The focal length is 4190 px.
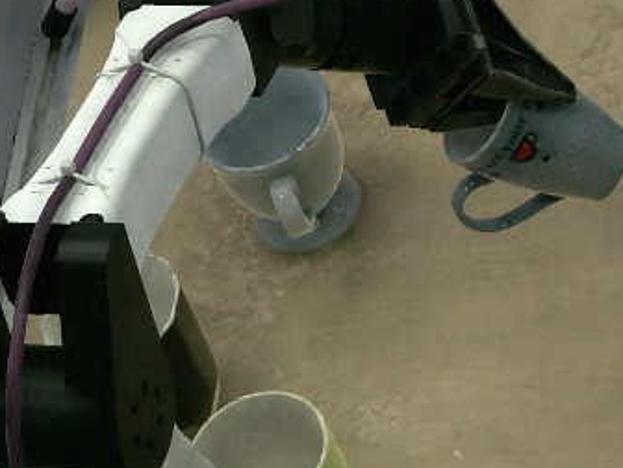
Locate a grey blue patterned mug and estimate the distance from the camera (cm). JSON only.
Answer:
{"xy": [566, 162], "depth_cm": 228.9}

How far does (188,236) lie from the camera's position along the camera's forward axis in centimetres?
254.5

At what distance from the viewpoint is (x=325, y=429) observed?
2289mm

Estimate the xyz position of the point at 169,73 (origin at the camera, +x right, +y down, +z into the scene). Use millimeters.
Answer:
(-69, -78, 2041)

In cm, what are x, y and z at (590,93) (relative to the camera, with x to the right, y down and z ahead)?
(16.7, -8.4, 251.6)

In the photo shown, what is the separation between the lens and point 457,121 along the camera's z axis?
89.02 inches

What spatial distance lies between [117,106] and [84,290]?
12.0 cm

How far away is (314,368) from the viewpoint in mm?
2452

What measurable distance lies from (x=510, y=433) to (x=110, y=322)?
498mm

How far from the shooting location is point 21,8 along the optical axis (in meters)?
2.75

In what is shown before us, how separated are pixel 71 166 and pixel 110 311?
8.1 cm

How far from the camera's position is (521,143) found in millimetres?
2272

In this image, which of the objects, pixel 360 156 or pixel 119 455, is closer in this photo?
pixel 119 455

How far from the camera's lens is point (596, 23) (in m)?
2.55

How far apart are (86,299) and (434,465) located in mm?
491

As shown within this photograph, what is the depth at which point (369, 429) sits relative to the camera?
7.915 feet
